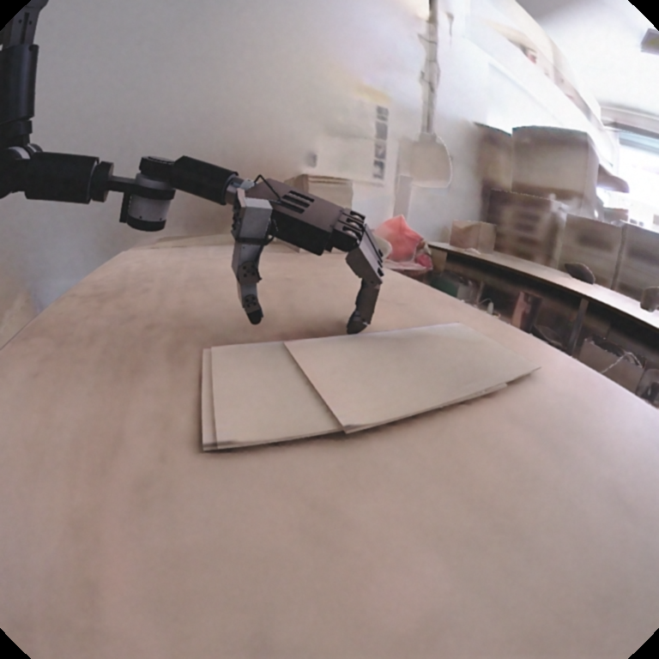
Tell me the distance between the camera and the spot at (243, 383). Roughly is fine.
Answer:
29 centimetres
How far is the cardboard sheet at (369, 378) located from the spot at (329, 432)? Roughly is fine.
Answer:
9 centimetres
distance camera the cardboard sheet at (369, 378)
Roughly is fine.
Answer:
31 centimetres
which one closer to camera, the pink bag at (402, 241) or the spot at (231, 393)?
Answer:
The spot at (231, 393)
